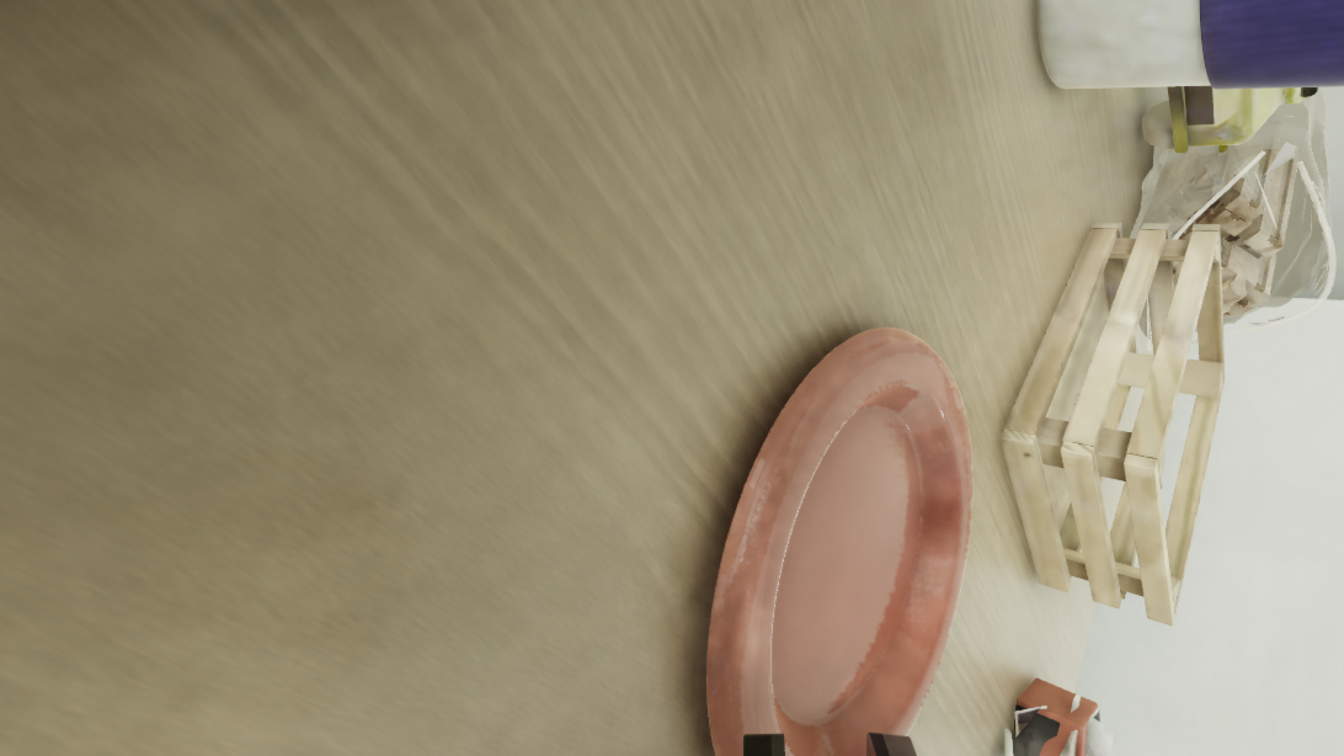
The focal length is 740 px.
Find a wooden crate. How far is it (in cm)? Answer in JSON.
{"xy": [1076, 386], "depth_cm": 38.8}
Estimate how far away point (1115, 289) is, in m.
0.420
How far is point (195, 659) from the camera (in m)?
0.094
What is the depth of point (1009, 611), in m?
0.343
